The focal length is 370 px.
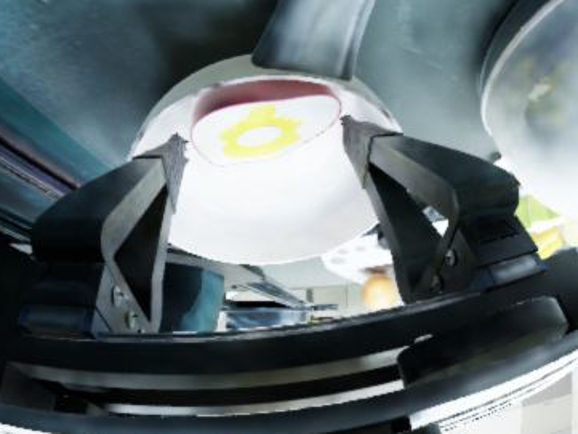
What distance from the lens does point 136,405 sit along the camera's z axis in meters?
0.08

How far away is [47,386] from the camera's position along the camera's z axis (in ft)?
0.25

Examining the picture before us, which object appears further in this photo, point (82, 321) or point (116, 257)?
point (116, 257)

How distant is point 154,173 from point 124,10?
57mm

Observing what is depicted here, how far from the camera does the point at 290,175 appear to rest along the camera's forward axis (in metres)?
0.19

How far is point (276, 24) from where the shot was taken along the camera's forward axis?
0.09m

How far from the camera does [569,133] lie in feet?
0.30

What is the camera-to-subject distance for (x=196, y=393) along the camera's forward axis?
0.265 ft

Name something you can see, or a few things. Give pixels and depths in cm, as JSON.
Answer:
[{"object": "toy food", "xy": [252, 109], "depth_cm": 10.8}]

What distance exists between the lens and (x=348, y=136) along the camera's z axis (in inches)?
5.63

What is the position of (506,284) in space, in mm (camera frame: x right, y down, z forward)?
(48, 17, 72)

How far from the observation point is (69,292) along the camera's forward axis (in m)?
0.07

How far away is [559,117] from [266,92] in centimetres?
9.4

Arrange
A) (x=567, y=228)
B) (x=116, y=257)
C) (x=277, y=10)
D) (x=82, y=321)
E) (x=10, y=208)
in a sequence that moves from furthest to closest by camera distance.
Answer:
(x=567, y=228) > (x=10, y=208) > (x=116, y=257) > (x=277, y=10) > (x=82, y=321)

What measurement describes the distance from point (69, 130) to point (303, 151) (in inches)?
4.86

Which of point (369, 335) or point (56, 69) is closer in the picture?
point (369, 335)

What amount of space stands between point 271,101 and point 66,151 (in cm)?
15.6

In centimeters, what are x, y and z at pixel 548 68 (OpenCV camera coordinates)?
(8.3, -4.1, 8.9)
